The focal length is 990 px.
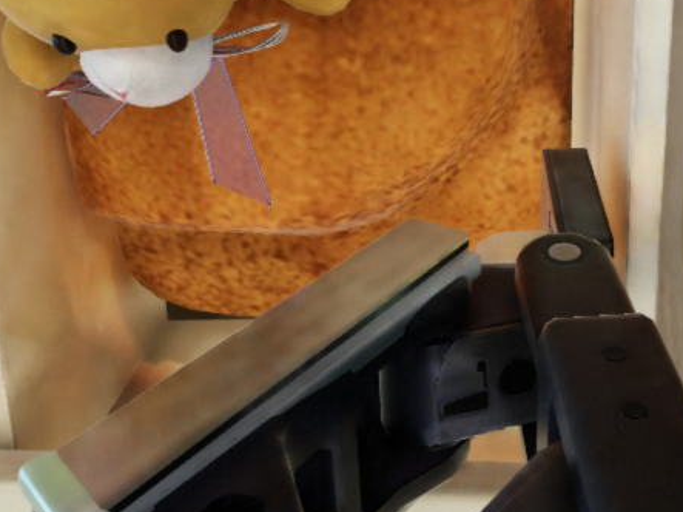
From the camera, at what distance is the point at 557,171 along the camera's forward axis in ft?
0.501

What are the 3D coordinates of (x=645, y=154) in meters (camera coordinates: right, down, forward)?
(0.046, -0.015, 0.146)

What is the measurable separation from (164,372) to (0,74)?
0.088 meters

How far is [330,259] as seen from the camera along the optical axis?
0.217m

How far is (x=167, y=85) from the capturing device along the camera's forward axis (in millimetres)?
142

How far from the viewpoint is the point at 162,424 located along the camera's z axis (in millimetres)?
91

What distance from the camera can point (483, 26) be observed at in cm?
17.2

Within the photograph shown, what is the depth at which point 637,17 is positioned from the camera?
0.139 m

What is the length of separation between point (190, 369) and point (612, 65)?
9.8cm

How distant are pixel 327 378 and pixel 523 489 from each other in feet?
0.078

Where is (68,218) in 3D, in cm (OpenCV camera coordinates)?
(-5.2, -0.8, 19.8)

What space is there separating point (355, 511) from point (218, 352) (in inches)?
1.04

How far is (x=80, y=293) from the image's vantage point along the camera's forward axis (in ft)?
0.671

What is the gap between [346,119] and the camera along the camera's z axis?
0.179m

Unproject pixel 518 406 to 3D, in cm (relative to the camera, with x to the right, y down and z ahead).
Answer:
(2.3, 1.9, 12.5)

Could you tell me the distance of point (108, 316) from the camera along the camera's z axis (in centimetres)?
22.0

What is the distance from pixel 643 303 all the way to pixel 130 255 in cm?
11.9
